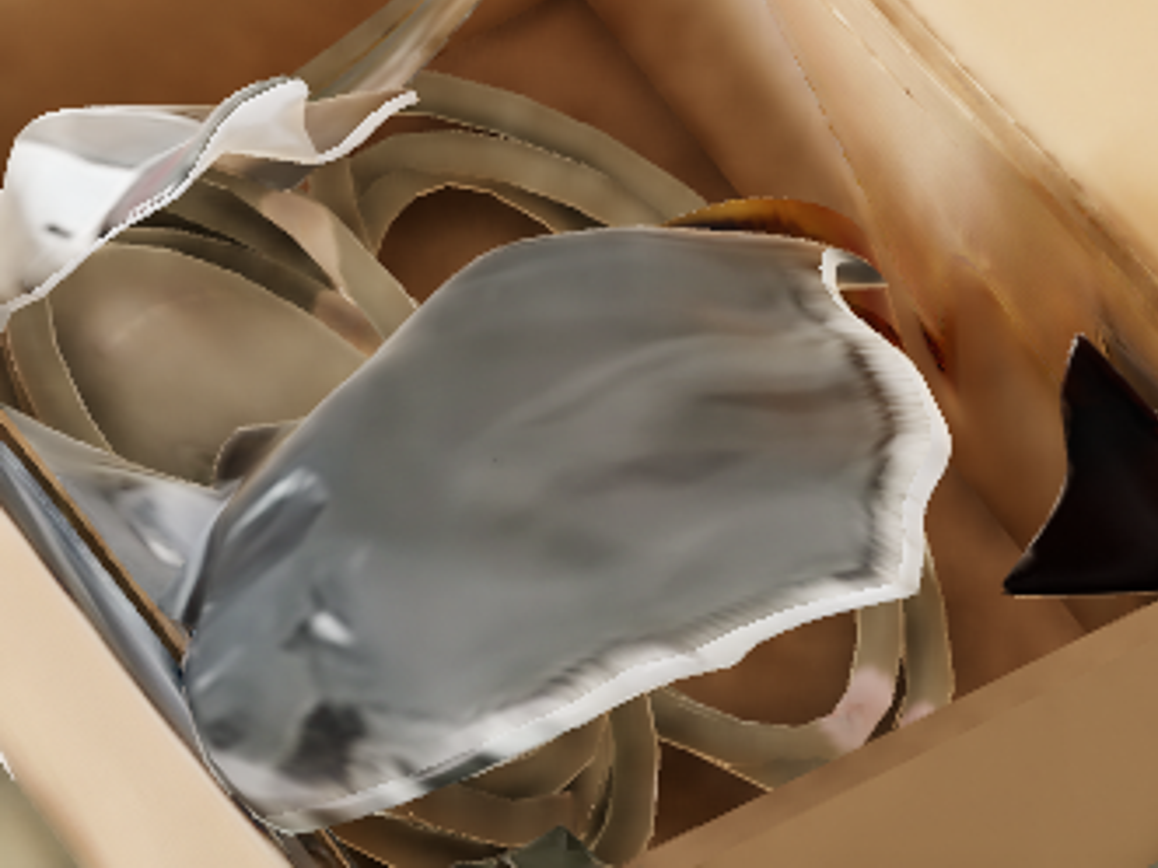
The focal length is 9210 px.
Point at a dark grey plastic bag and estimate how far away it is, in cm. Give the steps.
Location: (540, 498)
Opposite edges: (184, 636), (892, 343)
Apparent size = sqrt((892 - 184)**2 + (636 - 343)**2) = 766 px
Real size ~ 13.7 cm
Distance from the camera = focal length * real size / apparent size = 9210 * 13.7 / 766 = 164.7 cm
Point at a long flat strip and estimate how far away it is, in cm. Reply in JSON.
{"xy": [411, 19], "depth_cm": 177.4}
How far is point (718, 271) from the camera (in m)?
1.67
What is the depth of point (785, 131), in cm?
180.9
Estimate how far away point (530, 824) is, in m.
1.68
